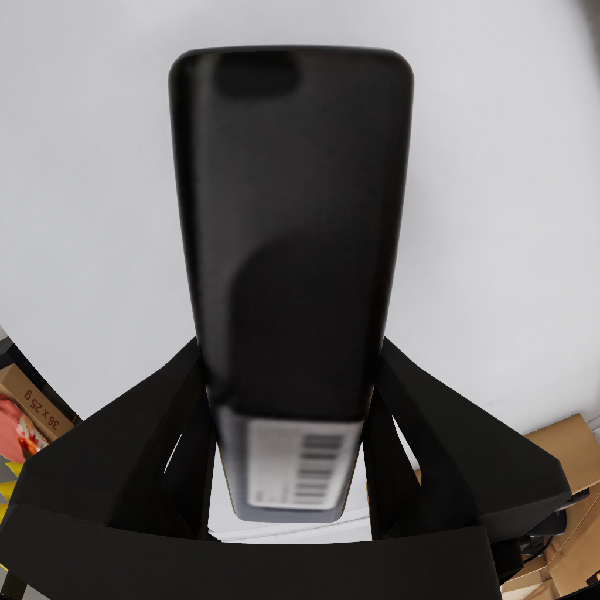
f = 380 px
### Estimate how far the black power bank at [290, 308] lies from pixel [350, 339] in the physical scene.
0.015 meters

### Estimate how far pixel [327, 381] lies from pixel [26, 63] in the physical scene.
0.196 meters

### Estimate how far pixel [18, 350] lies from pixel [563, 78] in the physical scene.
1.620 meters

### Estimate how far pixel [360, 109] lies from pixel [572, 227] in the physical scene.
0.192 meters

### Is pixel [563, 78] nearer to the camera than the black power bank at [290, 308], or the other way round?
the black power bank at [290, 308]

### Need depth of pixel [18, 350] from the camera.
1.176 meters

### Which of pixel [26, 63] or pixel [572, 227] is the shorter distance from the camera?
pixel [26, 63]

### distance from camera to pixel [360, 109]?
0.056 meters

